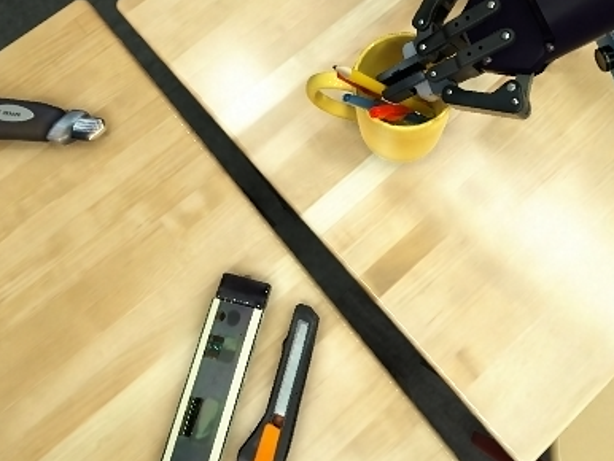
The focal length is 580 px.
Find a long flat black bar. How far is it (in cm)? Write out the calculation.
Pixel: (207, 379)
Edge pixels: (178, 405), (233, 421)
Apparent span = √((233 - 178)² + (421 - 405)²) = 57 px
Physical span ≈ 4.7 cm
Depth = focal length × physical span / apparent span = 580 × 4.7 / 57 = 47.8 cm
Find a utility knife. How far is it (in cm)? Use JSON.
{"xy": [299, 340], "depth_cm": 49.6}
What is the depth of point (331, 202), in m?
0.544
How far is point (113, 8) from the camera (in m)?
1.721
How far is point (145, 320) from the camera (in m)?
0.516
